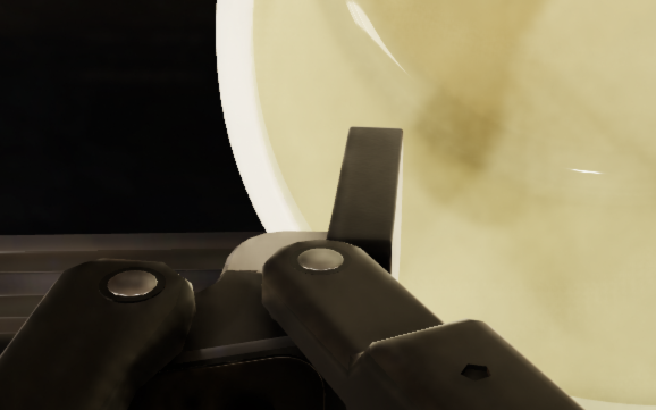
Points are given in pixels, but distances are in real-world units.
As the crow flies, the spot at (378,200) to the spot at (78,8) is 276 mm.
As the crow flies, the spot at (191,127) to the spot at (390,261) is 298 mm.
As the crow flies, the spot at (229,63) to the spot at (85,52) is 157 mm.
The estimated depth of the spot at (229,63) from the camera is 261 mm.
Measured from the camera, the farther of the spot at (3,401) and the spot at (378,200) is the spot at (378,200).
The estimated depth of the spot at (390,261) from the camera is 131 mm.
